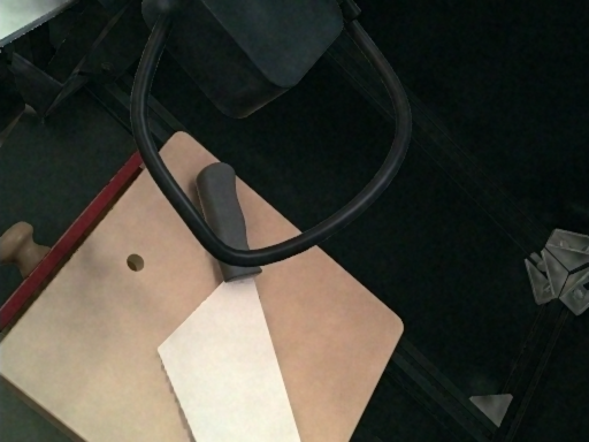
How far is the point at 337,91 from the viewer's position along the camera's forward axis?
2.263 ft

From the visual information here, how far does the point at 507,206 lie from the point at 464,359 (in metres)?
0.122

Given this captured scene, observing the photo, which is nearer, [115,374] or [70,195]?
[115,374]

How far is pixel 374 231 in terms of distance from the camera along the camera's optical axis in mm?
657

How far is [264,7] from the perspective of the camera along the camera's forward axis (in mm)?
286

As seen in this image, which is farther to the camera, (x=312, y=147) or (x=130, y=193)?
(x=312, y=147)

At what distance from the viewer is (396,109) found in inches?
12.31

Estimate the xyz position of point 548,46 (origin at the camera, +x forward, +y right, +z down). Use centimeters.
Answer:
(62.2, 16.0, -11.0)

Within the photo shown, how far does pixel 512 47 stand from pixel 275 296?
276 millimetres

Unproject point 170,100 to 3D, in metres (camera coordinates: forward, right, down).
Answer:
(0.610, -0.077, -0.074)

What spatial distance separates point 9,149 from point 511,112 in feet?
1.111

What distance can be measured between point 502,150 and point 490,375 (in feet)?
0.534

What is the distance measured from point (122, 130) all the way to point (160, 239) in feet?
0.522

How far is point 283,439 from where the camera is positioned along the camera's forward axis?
426 mm

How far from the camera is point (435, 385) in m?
0.615

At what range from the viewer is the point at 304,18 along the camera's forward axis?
11.64 inches

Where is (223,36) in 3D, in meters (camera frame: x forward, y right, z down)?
(0.275, -0.020, -0.052)

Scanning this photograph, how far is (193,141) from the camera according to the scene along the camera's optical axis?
46.9cm

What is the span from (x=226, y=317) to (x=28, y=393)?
0.311ft

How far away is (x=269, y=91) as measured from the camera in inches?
11.14

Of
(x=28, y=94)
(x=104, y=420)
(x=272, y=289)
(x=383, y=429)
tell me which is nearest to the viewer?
(x=104, y=420)

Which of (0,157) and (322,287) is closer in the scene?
(322,287)

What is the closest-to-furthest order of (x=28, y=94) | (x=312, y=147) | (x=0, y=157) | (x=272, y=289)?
(x=28, y=94), (x=272, y=289), (x=0, y=157), (x=312, y=147)
